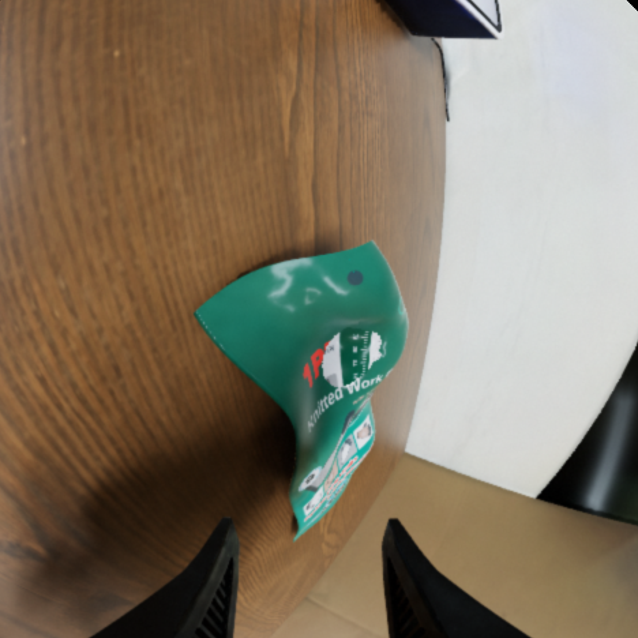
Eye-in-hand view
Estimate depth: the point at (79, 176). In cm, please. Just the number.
6.6
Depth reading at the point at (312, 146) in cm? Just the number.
15.0
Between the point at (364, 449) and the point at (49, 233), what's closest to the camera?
point at (49, 233)
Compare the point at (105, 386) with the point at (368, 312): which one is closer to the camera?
point at (105, 386)
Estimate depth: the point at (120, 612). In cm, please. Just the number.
9.6
